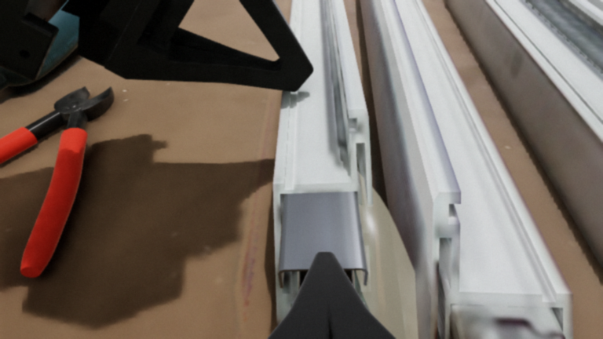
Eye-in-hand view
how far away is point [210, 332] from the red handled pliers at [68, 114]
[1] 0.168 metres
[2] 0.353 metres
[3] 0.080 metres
1
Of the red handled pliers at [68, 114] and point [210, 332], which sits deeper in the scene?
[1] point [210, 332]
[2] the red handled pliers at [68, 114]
2
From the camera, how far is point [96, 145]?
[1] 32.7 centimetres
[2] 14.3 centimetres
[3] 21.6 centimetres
3
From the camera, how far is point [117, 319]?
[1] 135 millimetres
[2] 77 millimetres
1
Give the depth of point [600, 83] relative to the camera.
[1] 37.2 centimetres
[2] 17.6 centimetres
2
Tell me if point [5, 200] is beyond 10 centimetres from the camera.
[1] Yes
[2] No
1
